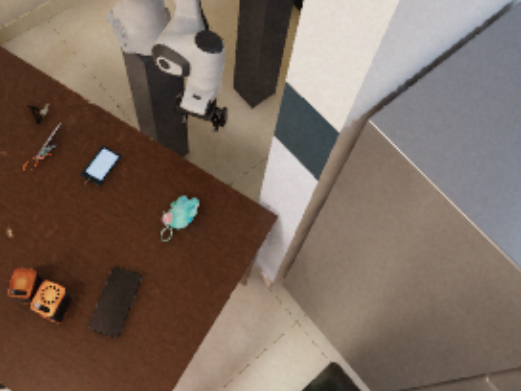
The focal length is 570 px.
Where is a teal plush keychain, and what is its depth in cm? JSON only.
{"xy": [184, 213], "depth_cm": 155.2}
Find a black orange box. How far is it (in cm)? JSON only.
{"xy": [54, 299], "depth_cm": 138.1}
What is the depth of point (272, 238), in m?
1.825
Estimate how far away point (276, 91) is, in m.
2.672
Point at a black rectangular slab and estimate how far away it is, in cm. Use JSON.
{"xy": [106, 322], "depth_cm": 145.2}
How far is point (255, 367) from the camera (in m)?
2.132
